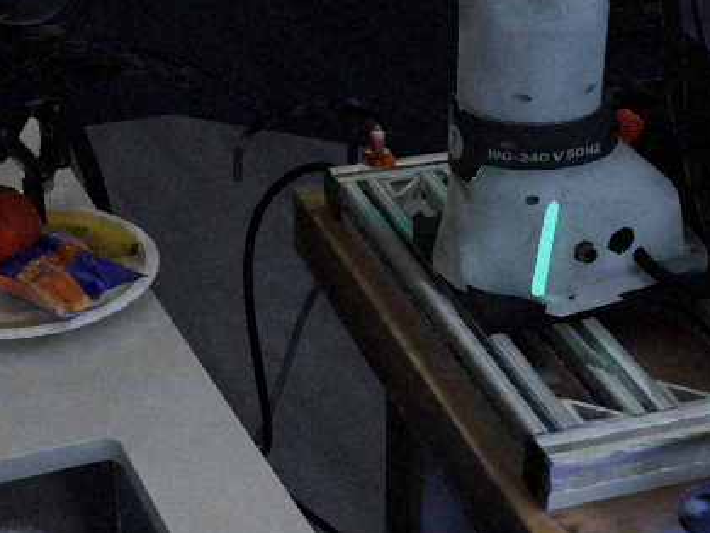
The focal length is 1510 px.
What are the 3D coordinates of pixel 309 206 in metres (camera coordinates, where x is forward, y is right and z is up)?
(1.428, -0.042, 0.056)

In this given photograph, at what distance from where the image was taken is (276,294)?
10.111 feet

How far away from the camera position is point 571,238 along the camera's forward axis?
114.5cm

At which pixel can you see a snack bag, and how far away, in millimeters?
(45, 272), 1194 millimeters

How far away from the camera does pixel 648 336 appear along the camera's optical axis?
3.974ft

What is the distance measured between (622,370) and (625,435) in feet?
0.28

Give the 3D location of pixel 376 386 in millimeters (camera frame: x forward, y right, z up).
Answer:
(2772, 40, -220)

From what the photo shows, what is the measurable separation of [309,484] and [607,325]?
1334mm

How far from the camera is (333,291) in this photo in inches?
54.12

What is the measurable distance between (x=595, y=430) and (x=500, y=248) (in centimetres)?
18.4

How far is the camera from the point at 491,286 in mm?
1159

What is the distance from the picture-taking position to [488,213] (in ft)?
3.76

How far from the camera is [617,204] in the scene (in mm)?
1152

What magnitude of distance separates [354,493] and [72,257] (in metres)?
1.33

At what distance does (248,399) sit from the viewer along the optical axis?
8.944 ft
